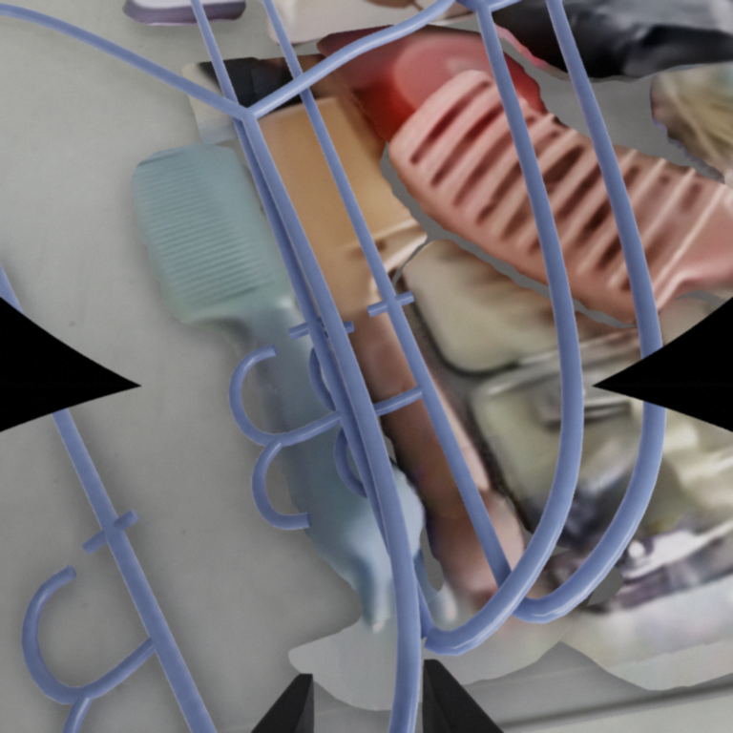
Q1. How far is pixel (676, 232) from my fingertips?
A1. roughly 169 mm

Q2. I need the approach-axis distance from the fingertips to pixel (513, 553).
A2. roughly 35 mm

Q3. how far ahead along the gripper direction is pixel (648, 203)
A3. roughly 106 mm

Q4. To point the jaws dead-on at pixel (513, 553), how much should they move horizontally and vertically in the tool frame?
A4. right: 38 mm; up: 11 mm

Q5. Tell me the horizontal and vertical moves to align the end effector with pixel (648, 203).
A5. right: 98 mm; up: 105 mm

